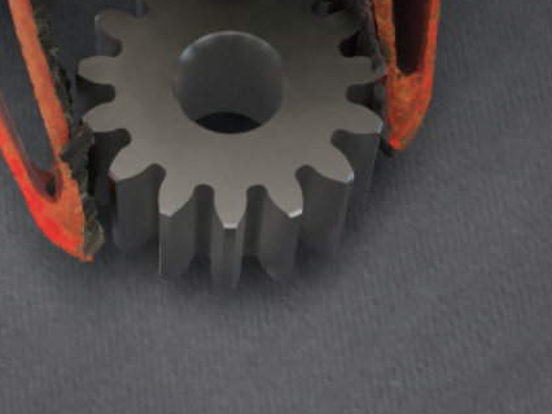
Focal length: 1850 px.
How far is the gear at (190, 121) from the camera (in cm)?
25.1
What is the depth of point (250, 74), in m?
0.26
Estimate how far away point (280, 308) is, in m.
0.29
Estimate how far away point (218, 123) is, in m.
0.30
